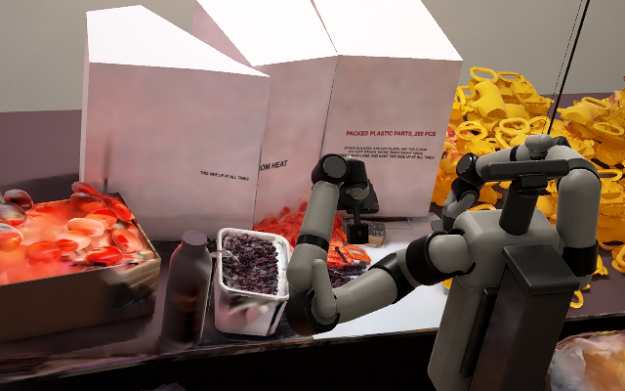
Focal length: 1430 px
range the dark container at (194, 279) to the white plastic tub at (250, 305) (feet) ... 0.6
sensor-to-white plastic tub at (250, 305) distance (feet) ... 10.2
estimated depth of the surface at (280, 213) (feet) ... 11.6
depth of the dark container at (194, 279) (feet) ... 9.8
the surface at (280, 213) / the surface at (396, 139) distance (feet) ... 1.1
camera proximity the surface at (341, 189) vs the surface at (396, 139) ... surface at (341, 189)
